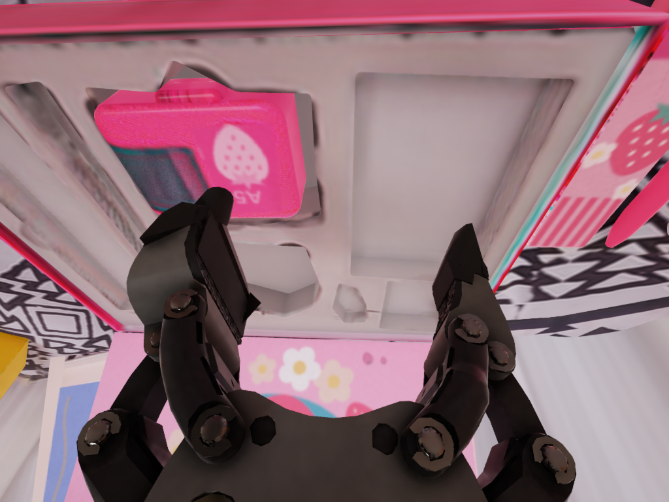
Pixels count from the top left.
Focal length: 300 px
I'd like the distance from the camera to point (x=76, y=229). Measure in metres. 0.207 meters
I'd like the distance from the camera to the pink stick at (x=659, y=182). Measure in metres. 0.192 meters
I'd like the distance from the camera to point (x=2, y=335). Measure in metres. 0.453 meters
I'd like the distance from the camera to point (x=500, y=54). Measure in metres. 0.105 meters
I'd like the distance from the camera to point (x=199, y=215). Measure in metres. 0.092 meters
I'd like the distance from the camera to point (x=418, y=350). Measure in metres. 0.261 meters
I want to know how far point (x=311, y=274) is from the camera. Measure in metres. 0.247 meters
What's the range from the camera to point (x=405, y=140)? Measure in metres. 0.150 meters
